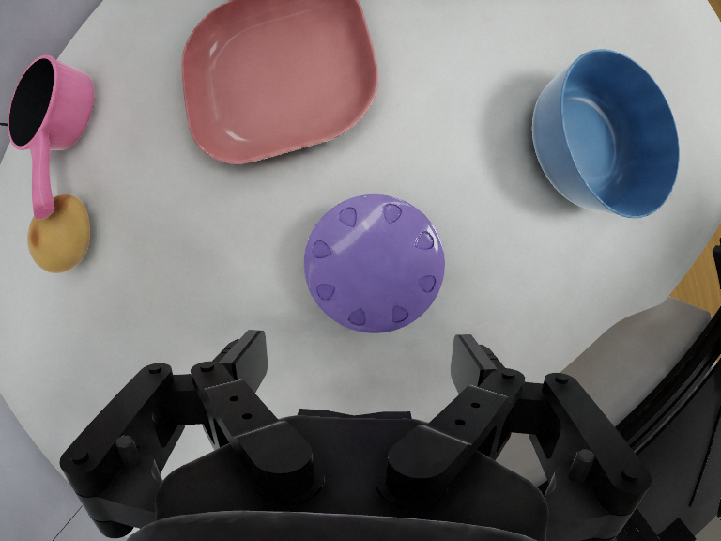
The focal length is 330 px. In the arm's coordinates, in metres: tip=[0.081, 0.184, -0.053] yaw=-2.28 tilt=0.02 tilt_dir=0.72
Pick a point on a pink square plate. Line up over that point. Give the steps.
Pink square plate: at (306, 70)
Going straight down, the gripper lands at: (361, 324)
Offset right in the picture ≈ -0.042 m
Offset up in the picture ≈ 0.163 m
Picture right, in the arm's axes = (cos(yaw), sin(yaw)) = (cos(-2.28), sin(-2.28)) = (-0.651, -0.759)
Picture up, in the arm's axes = (-sin(yaw), cos(yaw)) = (0.759, -0.651)
Move = offset right × picture right + offset up × picture up = -0.042 × (-0.651, -0.759) + 0.163 × (0.759, -0.651) = (0.151, -0.074) m
Target = tip + move = (0.081, 0.184) + (0.151, -0.074) = (0.232, 0.110) m
Distance to move = √(0.151² + (-0.074)²) = 0.168 m
Already lined up (within 0.02 m)? 0.168 ≥ 0.02, so no
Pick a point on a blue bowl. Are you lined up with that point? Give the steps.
Blue bowl: at (608, 117)
Going straight down, the gripper lands at: (361, 324)
Offset right in the picture ≈ 0.195 m
Offset up in the picture ≈ 0.150 m
Picture right, in the arm's axes = (cos(yaw), sin(yaw)) = (cos(-2.28), sin(-2.28)) = (-0.651, -0.759)
Picture up, in the arm's axes = (-sin(yaw), cos(yaw)) = (0.759, -0.651)
Move = offset right × picture right + offset up × picture up = 0.195 × (-0.651, -0.759) + 0.150 × (0.759, -0.651) = (-0.013, -0.246) m
Target = tip + move = (0.081, 0.184) + (-0.013, -0.246) = (0.068, -0.062) m
Distance to move = √((-0.013)² + (-0.246)²) = 0.246 m
Lined up (within 0.02 m)? 0.246 ≥ 0.02, so no
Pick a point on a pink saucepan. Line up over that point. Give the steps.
Pink saucepan: at (34, 122)
Going straight down, the gripper lands at: (361, 324)
Offset right in the picture ≈ -0.327 m
Offset up in the picture ≈ 0.167 m
Picture right, in the arm's axes = (cos(yaw), sin(yaw)) = (cos(-2.28), sin(-2.28)) = (-0.651, -0.759)
Picture up, in the arm's axes = (-sin(yaw), cos(yaw)) = (0.759, -0.651)
Move = offset right × picture right + offset up × picture up = -0.327 × (-0.651, -0.759) + 0.167 × (0.759, -0.651) = (0.340, 0.139) m
Target = tip + move = (0.081, 0.184) + (0.340, 0.139) = (0.421, 0.323) m
Distance to move = √(0.340² + 0.139²) = 0.367 m
Already lined up (within 0.02 m)? 0.367 ≥ 0.02, so no
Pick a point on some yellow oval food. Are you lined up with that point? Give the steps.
Yellow oval food: at (67, 250)
Going straight down, the gripper lands at: (361, 324)
Offset right in the picture ≈ -0.244 m
Offset up in the picture ≈ 0.040 m
Picture right, in the arm's axes = (cos(yaw), sin(yaw)) = (cos(-2.28), sin(-2.28)) = (-0.651, -0.759)
Picture up, in the arm's axes = (-sin(yaw), cos(yaw)) = (0.759, -0.651)
Move = offset right × picture right + offset up × picture up = -0.244 × (-0.651, -0.759) + 0.040 × (0.759, -0.651) = (0.189, 0.159) m
Target = tip + move = (0.081, 0.184) + (0.189, 0.159) = (0.270, 0.343) m
Distance to move = √(0.189² + 0.159²) = 0.247 m
Lined up (within 0.02 m)? 0.247 ≥ 0.02, so no
